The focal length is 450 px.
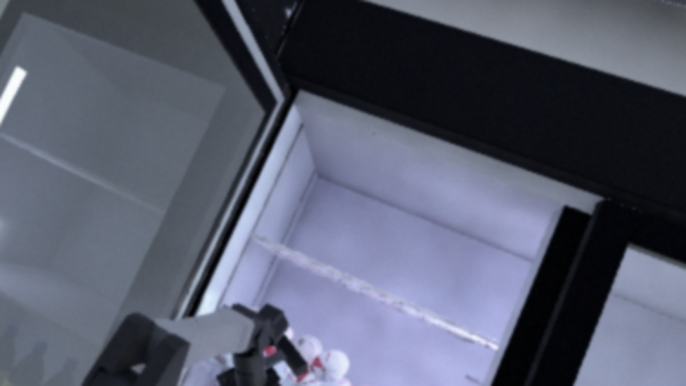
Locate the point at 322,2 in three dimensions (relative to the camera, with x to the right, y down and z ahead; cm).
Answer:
(-6.3, -41.9, 108.7)

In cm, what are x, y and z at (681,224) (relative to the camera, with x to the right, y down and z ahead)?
(64.3, 7.6, 99.1)

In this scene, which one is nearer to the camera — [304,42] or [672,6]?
[304,42]

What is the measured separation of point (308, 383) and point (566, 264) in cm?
59.3

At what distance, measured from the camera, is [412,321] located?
1.482m

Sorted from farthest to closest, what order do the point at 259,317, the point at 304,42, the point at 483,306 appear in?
the point at 483,306 > the point at 304,42 > the point at 259,317

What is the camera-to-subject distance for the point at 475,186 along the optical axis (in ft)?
3.658

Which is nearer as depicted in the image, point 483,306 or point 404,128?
point 404,128

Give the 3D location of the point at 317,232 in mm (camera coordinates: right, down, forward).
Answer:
(-107, 149, 1570)

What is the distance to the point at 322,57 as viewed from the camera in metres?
1.050

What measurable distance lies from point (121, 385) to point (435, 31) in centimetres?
92.3

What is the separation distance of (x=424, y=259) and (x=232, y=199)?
795 mm

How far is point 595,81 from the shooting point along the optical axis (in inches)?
40.00

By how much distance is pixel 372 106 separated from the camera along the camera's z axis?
40.68 inches

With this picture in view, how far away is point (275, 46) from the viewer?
105.3cm

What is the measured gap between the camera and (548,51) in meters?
1.803

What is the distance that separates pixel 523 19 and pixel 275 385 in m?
1.609

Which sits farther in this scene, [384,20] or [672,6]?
[672,6]

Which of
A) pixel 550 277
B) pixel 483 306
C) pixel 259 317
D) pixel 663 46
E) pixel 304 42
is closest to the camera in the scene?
pixel 259 317

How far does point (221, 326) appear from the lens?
0.607m

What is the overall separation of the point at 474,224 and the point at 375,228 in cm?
32.2

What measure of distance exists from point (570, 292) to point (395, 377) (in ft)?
2.341

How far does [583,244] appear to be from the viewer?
94.9 centimetres
